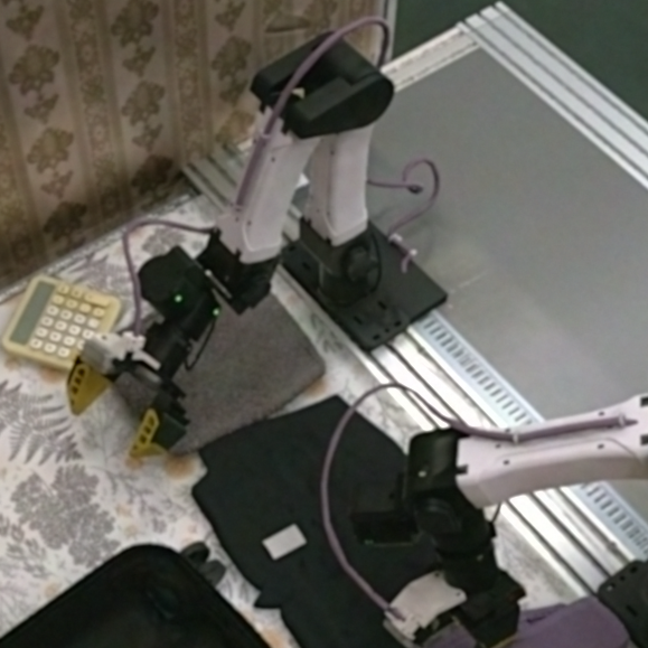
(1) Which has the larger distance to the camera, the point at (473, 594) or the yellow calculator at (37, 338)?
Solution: The yellow calculator at (37, 338).
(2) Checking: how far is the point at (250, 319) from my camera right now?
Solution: 1.69 m.
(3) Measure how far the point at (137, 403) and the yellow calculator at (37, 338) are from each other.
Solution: 0.17 m.
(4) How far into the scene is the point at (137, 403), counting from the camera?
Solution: 1.61 m.
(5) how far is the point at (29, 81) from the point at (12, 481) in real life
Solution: 0.48 m.
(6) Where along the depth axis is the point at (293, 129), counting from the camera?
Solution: 1.37 m.
